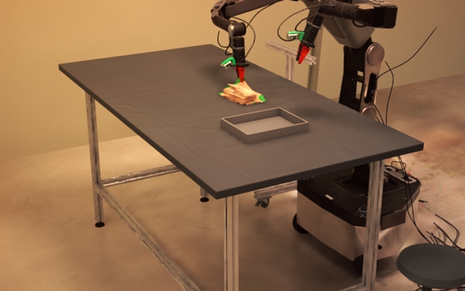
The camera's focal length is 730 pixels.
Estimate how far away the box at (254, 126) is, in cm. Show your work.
Real size ≈ 30.0 cm
Edge pixels: (228, 132), (301, 118)
Size in pixels = √((301 - 228)² + (132 - 118)²) = 74 px
Depth = focal length · real size / size in pixels = 730 · 30.0 / 74 = 295.9 cm
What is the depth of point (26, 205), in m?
4.359
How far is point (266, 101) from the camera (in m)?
3.247
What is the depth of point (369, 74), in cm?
348.9
